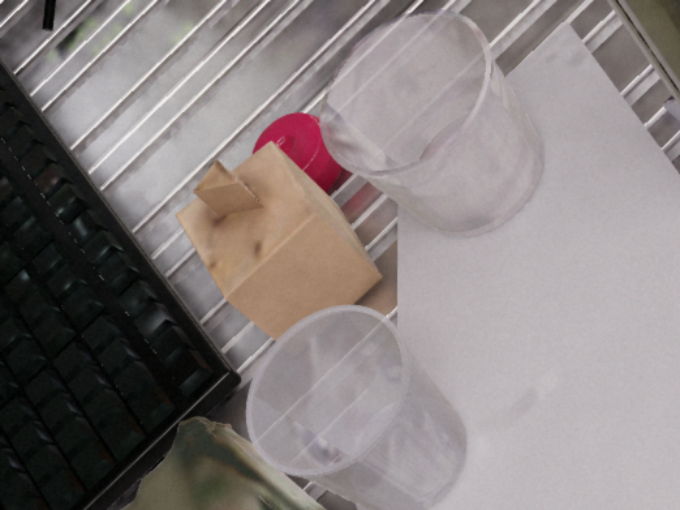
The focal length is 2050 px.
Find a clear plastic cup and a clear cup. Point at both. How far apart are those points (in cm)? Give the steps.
Clear plastic cup: at (440, 123), depth ≈ 95.0 cm
Clear cup: at (382, 459), depth ≈ 81.9 cm
Offset in the image plane ≈ 15.2 cm
Depth offset = 95.0 - 81.9 = 13.1 cm
Distance = √(offset in the image plane² + depth offset²) = √(15.2² + 13.1²) = 20.1 cm
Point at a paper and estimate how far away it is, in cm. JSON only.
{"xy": [575, 440], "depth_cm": 84.8}
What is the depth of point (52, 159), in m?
1.054
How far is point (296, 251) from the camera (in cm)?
89.7
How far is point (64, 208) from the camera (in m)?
1.030
